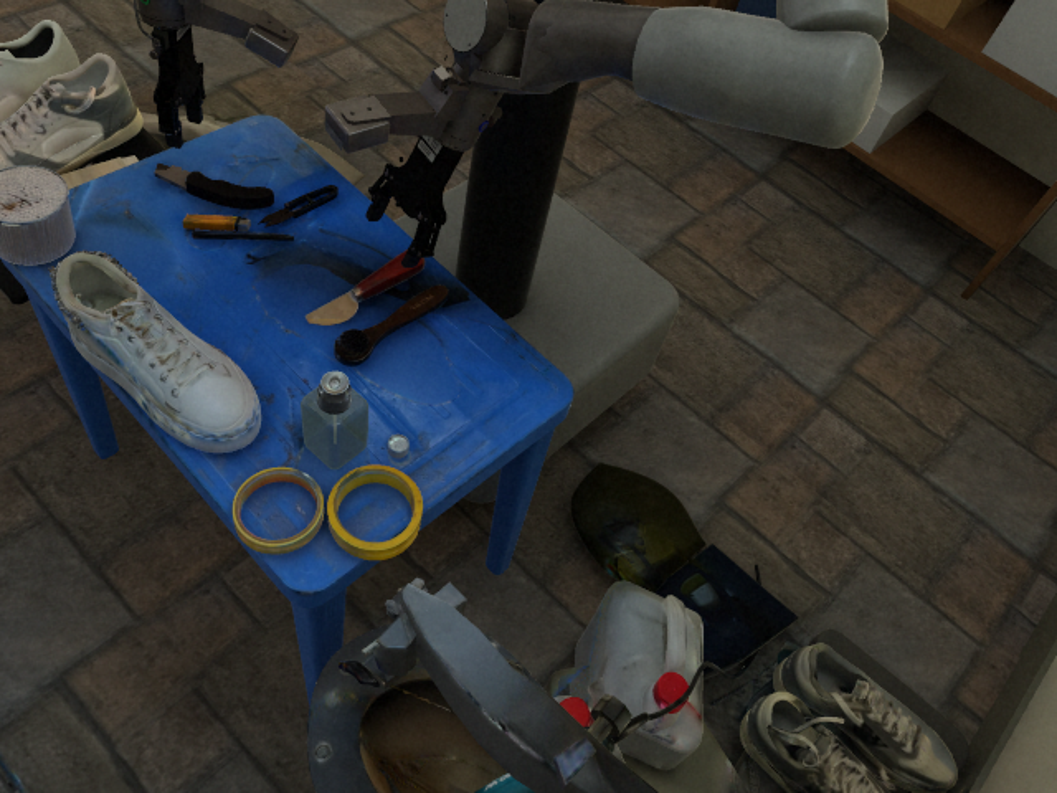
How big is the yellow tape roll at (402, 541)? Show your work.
Physical size ≈ 10.5 cm
Edge pixels: (374, 464), (374, 560)
Apparent size = 560 - 464 = 96 px
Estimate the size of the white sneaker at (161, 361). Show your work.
Physical size ≈ 27.2 cm
Edge pixels: (56, 266), (250, 442)
Apparent size = sqrt((250 - 56)^2 + (442 - 266)^2) = 262 px
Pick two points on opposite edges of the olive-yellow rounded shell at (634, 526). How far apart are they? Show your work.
Physical size ≈ 23.2 cm
Edge pixels: (586, 475), (675, 571)
Apparent size = sqrt((675 - 586)^2 + (571 - 475)^2) = 131 px
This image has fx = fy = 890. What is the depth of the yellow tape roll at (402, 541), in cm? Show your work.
Depth = focal length * physical size / apparent size = 890 * 10.5 / 96 = 97.3 cm
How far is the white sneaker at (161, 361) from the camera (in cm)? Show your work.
Depth = focal length * physical size / apparent size = 890 * 27.2 / 262 = 92.4 cm
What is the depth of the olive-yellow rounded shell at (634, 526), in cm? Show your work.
Depth = focal length * physical size / apparent size = 890 * 23.2 / 131 = 157.6 cm
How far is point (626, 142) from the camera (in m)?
2.294
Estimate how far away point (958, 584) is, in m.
1.672
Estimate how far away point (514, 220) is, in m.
1.310
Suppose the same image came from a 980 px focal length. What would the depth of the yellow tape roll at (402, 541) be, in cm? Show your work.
Depth = focal length * physical size / apparent size = 980 * 10.5 / 96 = 107.2 cm
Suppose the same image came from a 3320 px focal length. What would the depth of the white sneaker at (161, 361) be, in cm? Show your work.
Depth = focal length * physical size / apparent size = 3320 * 27.2 / 262 = 344.7 cm
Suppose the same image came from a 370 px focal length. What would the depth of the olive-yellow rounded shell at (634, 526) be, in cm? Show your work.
Depth = focal length * physical size / apparent size = 370 * 23.2 / 131 = 65.5 cm
